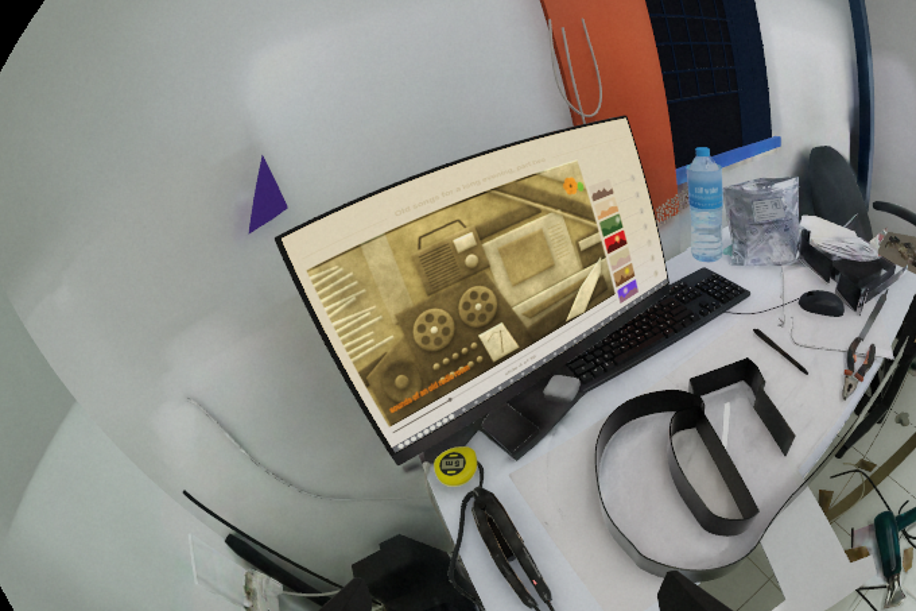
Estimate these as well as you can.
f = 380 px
(1) distance from fingertips to the dark grey curved strip at <718, 486>?
A) 0.44 m
B) 0.28 m
Solution: A) 0.44 m
(2) Is the robot's tool lined up with the point at <551, 294>, allowing 0.03 m of error?
A) No
B) Yes
Solution: A) No
(3) How much more forward travel do the fingers need to be level with the yellow tape measure at <462, 471>?
A) 1.60 m
B) 0.18 m
C) 0.38 m
D) 0.78 m
Solution: C) 0.38 m
(4) The distance from the gripper fingertips to the point at <414, 192> is what?
A) 0.40 m
B) 0.62 m
C) 0.96 m
D) 1.50 m
Solution: A) 0.40 m
(5) Quick check: fingertips to the point at <469, 387>, along the approach axis, how far?
A) 0.23 m
B) 0.38 m
C) 0.63 m
Solution: B) 0.38 m
(6) Lateral offset direction of the yellow tape measure at <462, 471> relative to the TCP: left or right?
A) right
B) left
Solution: B) left
(7) Distance the end effector must still advance to draw level with the point at <551, 294>?
A) 0.44 m
B) 0.25 m
Solution: A) 0.44 m
(8) Does the point at <469, 387> lie left or right of the jaws?
A) right
B) left
Solution: B) left
